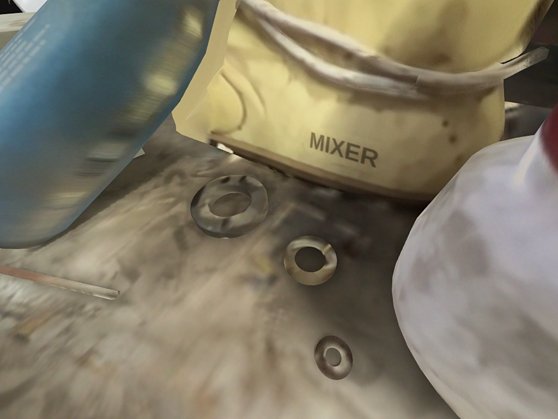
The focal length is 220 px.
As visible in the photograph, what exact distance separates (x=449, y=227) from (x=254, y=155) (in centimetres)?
16.1

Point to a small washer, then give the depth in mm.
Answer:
(325, 367), 102 mm

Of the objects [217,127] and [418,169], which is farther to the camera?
[217,127]

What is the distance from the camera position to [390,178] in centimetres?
15.8

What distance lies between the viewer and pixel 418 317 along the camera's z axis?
92 millimetres

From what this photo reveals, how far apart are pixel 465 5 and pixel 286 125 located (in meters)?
0.115

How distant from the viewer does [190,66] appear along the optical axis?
0.160 m

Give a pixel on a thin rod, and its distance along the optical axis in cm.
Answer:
(35,277), 13.9 cm

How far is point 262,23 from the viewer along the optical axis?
0.144 m

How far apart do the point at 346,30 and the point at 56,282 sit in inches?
9.05

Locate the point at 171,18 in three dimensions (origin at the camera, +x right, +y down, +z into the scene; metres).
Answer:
(-0.067, -0.119, 0.135)

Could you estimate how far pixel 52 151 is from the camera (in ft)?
0.420

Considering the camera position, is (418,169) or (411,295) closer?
(411,295)

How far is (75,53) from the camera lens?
118 millimetres

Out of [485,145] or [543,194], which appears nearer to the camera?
[543,194]

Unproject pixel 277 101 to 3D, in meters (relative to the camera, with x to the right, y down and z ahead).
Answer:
(-0.001, -0.087, 0.174)

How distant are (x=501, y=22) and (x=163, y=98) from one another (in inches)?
7.91

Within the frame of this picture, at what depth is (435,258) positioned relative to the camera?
0.081 meters

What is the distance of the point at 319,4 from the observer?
12.0cm
